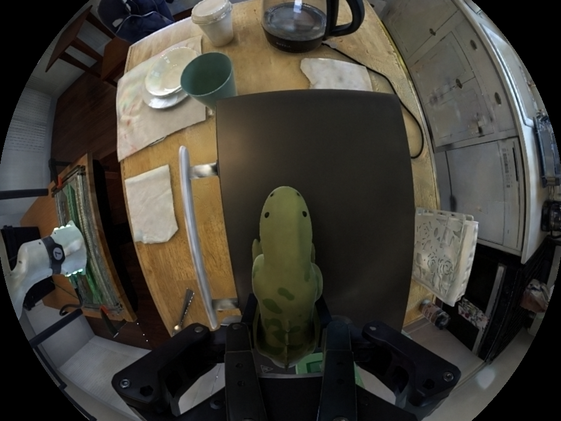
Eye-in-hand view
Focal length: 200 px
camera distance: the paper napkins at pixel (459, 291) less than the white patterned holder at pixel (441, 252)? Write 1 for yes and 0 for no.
1

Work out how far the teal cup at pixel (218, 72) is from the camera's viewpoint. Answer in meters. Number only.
0.286

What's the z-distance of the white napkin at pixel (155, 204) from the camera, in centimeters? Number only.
38.1

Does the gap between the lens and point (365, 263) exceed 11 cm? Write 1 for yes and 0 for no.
1

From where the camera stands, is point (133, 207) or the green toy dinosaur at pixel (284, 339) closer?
green toy dinosaur at pixel (284, 339)

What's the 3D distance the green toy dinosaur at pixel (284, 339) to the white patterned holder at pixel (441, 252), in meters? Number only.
0.360

